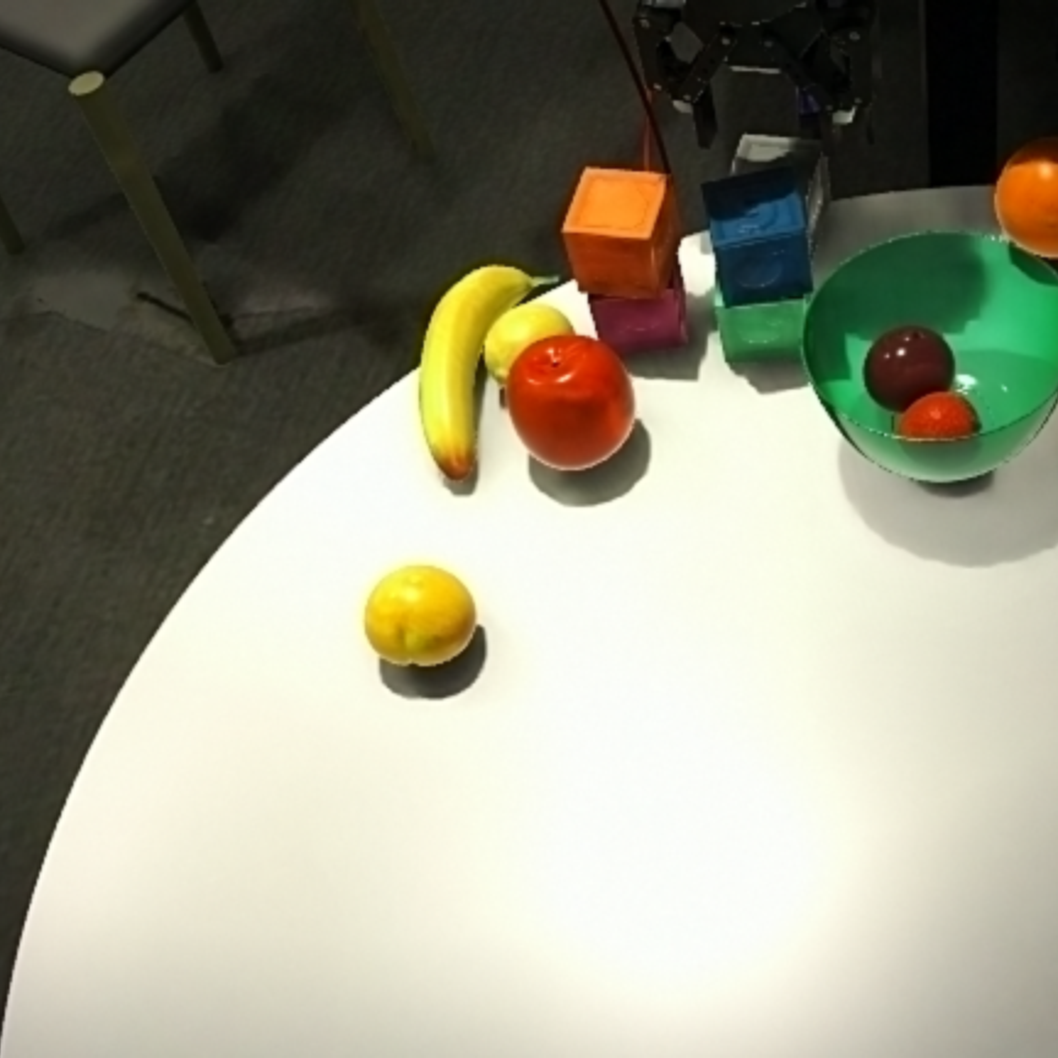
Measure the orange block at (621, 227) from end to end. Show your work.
Actual span ≈ 7.4 cm
Edge pixels: (616, 296), (627, 171)
Span in pixels = √((627 − 616)² + (296 − 171)²) = 125 px
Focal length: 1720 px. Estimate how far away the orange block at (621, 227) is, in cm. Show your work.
Depth = focal length × actual span ÷ span in pixels = 1720 × 7.4 ÷ 125 = 101.8 cm
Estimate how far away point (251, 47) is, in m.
2.584
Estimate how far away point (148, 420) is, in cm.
216.2
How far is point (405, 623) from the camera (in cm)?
93.6
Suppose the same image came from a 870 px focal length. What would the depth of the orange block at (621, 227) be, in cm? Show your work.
Depth = focal length × actual span ÷ span in pixels = 870 × 7.4 ÷ 125 = 51.5 cm
